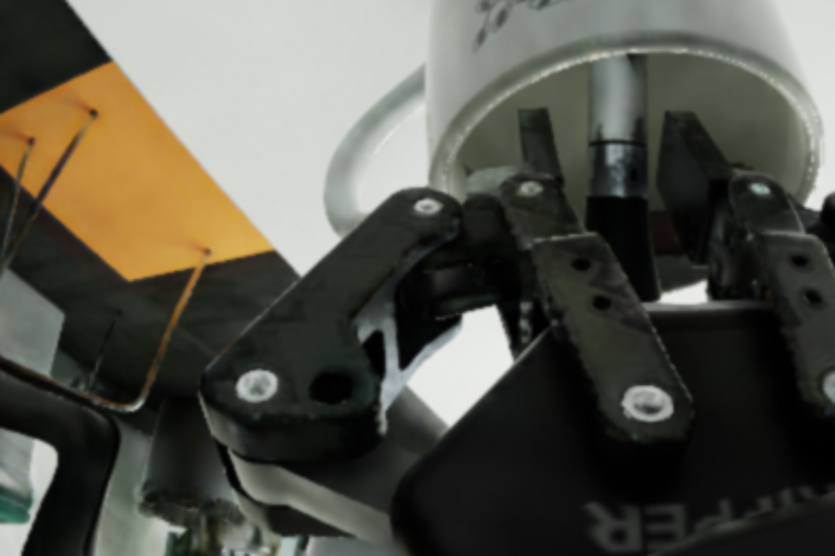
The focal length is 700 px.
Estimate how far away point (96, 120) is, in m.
1.262
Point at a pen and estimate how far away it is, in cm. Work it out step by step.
Pixel: (625, 90)
Endpoints: (588, 124), (647, 124)
Apparent span = 647 - 588 = 59 px
True span ≈ 1.4 cm
Distance = focal length × true span / apparent span = 700 × 1.4 / 59 = 16.6 cm
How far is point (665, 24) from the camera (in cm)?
11.7
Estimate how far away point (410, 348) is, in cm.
12.2
